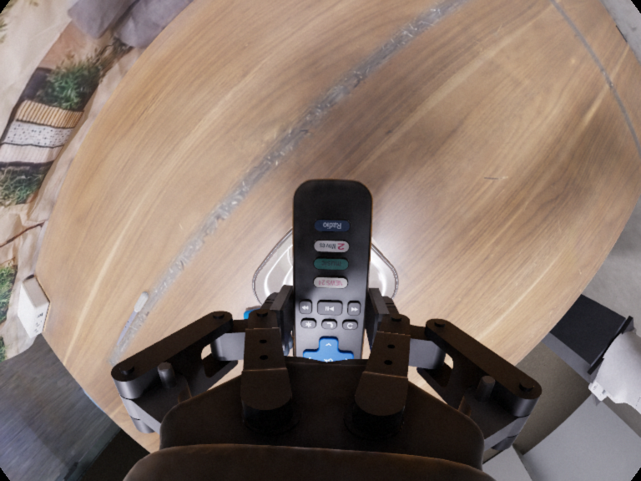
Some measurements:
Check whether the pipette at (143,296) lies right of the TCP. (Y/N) N
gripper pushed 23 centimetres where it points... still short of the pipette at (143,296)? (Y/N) N
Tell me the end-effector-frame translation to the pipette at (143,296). 26.3 centimetres to the left, 7.2 centimetres down, 14.3 centimetres forward
